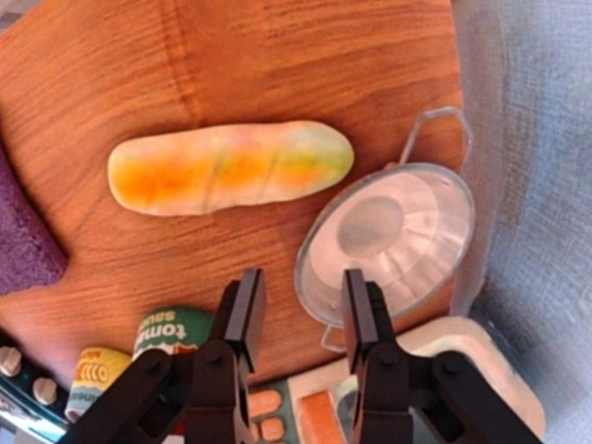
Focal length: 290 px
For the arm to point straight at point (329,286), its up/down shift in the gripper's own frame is 3 centimetres down.
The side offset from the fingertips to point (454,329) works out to 12 centimetres right.
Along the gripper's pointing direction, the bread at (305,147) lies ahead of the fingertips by 2 centimetres.
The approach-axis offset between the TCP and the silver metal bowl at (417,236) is 5 centimetres.
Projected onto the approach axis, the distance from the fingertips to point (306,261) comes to 3 centimetres.
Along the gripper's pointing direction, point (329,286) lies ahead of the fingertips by 3 centimetres.
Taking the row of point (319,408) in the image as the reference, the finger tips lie above it.
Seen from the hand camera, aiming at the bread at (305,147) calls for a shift up.
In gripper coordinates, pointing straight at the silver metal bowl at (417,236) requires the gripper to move down.
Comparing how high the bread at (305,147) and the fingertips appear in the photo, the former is higher.
